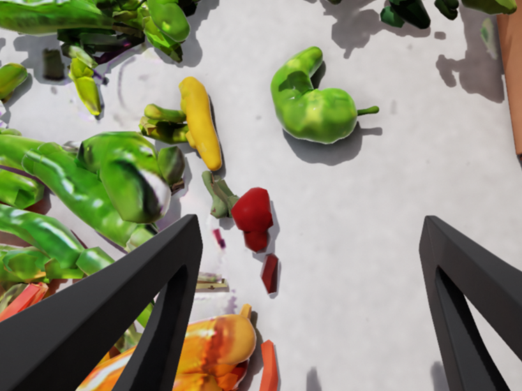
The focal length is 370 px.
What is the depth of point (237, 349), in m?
0.198
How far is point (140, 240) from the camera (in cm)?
21.3
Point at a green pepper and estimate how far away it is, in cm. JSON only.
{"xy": [20, 150], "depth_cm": 24.4}
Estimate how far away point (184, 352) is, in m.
0.203
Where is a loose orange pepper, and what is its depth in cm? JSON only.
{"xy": [215, 349], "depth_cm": 19.9}
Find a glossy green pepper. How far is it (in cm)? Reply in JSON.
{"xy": [304, 120], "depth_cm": 21.0}
